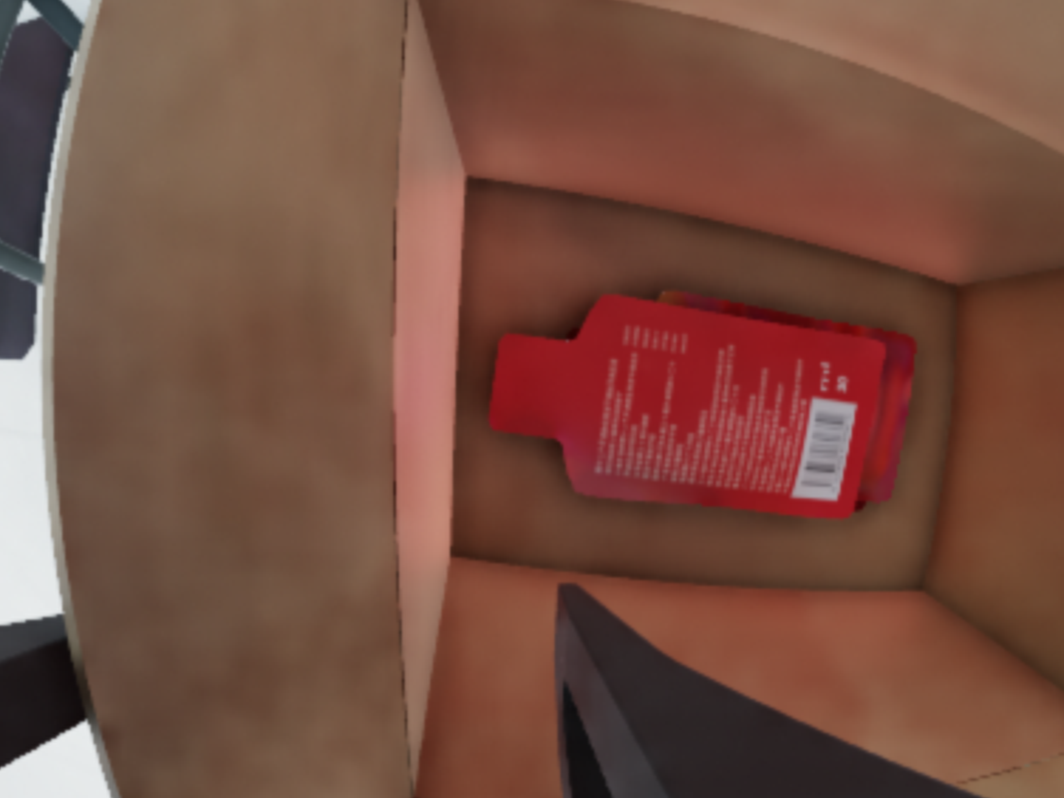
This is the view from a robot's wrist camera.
What width must the gripper clear to close on the red sachet at x=657, y=394?
A: 4 cm B: 7 cm
B
